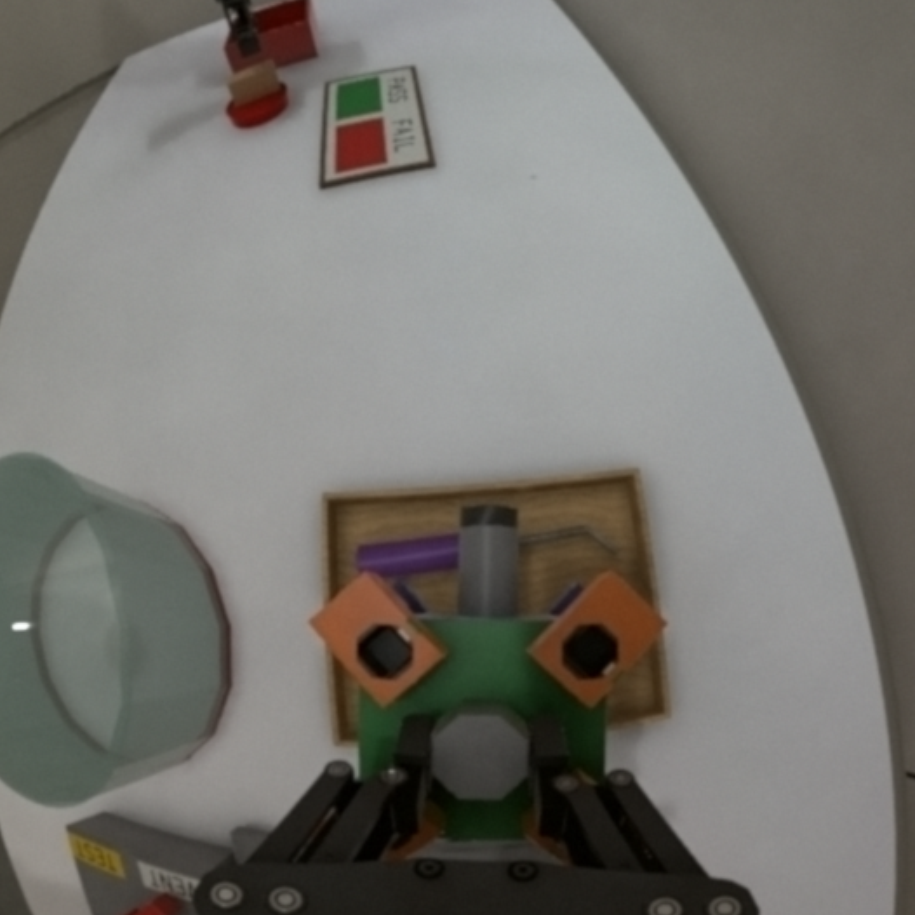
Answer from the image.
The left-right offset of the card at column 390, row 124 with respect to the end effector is 8 cm left.
